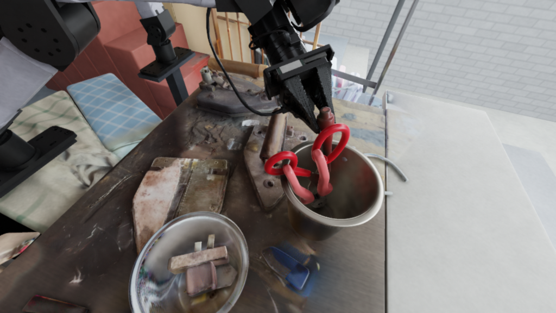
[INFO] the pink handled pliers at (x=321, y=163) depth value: 24 centimetres.
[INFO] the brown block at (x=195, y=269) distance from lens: 26 centimetres.
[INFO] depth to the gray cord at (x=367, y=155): 50 centimetres.
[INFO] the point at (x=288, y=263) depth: 34 centimetres.
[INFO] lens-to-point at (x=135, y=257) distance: 34 centimetres.
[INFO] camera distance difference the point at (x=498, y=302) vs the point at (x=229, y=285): 4 centimetres.
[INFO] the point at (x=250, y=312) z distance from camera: 30 centimetres.
